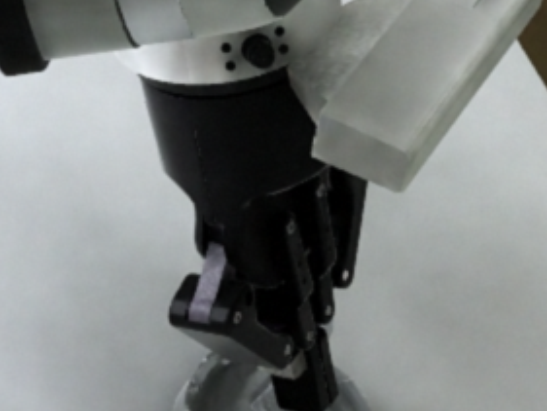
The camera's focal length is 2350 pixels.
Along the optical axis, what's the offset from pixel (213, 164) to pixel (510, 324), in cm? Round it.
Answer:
about 23 cm
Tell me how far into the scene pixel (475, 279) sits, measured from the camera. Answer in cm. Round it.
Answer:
about 111 cm
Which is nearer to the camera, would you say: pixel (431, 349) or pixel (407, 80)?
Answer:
pixel (407, 80)
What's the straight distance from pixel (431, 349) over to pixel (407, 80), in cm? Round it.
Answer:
about 27 cm
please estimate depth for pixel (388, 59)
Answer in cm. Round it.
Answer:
about 84 cm
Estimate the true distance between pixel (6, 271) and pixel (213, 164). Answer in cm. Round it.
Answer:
about 15 cm
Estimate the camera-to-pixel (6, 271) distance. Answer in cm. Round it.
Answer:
about 98 cm
